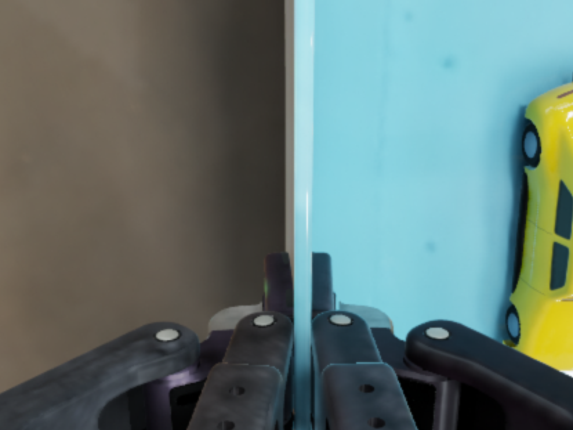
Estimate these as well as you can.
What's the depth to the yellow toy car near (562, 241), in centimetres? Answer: Estimated at 20.8cm.
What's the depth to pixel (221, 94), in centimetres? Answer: Estimated at 26.8cm.
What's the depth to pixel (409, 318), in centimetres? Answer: Estimated at 24.3cm.
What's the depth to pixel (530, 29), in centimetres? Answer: Estimated at 21.2cm.
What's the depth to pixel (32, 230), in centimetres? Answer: Estimated at 27.5cm.
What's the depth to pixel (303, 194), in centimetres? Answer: Estimated at 11.8cm.
